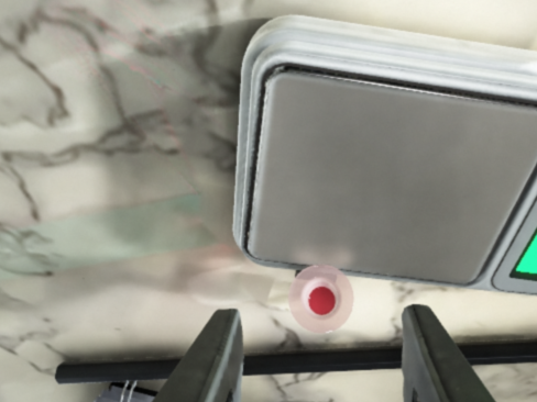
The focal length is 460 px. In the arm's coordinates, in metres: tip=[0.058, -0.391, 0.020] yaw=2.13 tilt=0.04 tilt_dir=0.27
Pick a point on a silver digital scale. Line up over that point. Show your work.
Silver digital scale: pixel (512, 185)
Spot straight below the gripper: (321, 277)
Gap right in the image ≈ 0.040 m
Gap up in the image ≈ 0.027 m
Image right, in the arm's axes = (cos(yaw), sin(yaw)) = (cos(2.13), sin(2.13)) = (-0.531, 0.848)
Image up, in the arm's axes = (-sin(yaw), cos(yaw)) = (-0.848, -0.531)
Move = gap right × image right + gap up × image up = 0.040 × (-0.531, 0.848) + 0.027 × (-0.848, -0.531) = (-0.044, 0.020) m
New position = tip + move = (0.058, -0.391) + (-0.044, 0.020) = (0.014, -0.371) m
Length of the move = √((-0.044)² + 0.020²) = 0.048 m
Lined up before moving (within 0.02 m)? 0.048 ≥ 0.02, so no
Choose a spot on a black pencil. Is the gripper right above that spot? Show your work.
Black pencil: pixel (261, 361)
Spot straight below the gripper: (321, 277)
Gap right in the image ≈ -0.019 m
Gap up in the image ≈ -0.057 m
Image right, in the arm's axes = (cos(yaw), sin(yaw)) = (cos(2.13), sin(2.13)) = (-0.531, 0.848)
Image up, in the arm's axes = (-sin(yaw), cos(yaw)) = (-0.848, -0.531)
Move = gap right × image right + gap up × image up = -0.019 × (-0.531, 0.848) + (-0.057) × (-0.848, -0.531) = (0.058, 0.014) m
New position = tip + move = (0.058, -0.391) + (0.058, 0.014) = (0.116, -0.377) m
Length of the move = √(0.058² + 0.014²) = 0.060 m
Lined up (within 0.02 m)? 0.060 ≥ 0.02, so no
